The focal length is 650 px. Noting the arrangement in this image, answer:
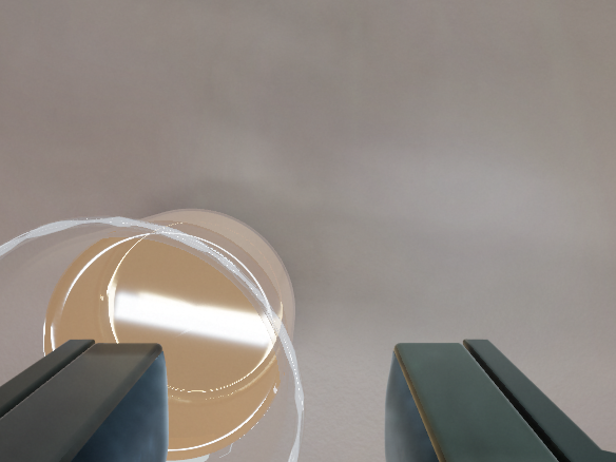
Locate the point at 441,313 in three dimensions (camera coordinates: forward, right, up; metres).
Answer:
(0.227, 0.047, -0.029)

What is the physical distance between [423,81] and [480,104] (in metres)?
0.021

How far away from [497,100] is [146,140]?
4.71 inches

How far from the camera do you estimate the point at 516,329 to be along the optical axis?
227 millimetres

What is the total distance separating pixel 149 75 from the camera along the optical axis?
22.0 centimetres

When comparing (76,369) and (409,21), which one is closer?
(76,369)

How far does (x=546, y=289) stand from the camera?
0.742ft

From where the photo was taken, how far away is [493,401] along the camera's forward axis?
74 millimetres

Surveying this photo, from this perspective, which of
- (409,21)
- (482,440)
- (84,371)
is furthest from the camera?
(409,21)

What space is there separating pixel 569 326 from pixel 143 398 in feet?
0.600

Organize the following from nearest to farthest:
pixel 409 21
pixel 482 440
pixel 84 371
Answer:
pixel 482 440
pixel 84 371
pixel 409 21

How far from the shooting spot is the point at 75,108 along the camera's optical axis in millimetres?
221

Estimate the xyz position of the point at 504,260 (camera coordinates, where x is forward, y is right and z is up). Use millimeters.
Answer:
(225, 68, -10)

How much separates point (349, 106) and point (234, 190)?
4.8cm

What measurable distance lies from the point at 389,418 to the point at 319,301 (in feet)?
0.465

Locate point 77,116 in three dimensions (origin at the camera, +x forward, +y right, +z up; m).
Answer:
(0.221, -0.078, 0.039)

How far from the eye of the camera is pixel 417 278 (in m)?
0.226

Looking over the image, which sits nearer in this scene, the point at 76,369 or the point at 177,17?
the point at 76,369

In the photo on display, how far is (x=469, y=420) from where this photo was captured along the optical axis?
0.225 ft

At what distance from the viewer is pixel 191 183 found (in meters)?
0.223

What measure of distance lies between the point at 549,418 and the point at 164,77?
18.2 cm

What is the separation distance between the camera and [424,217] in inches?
8.81

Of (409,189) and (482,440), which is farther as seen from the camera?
(409,189)
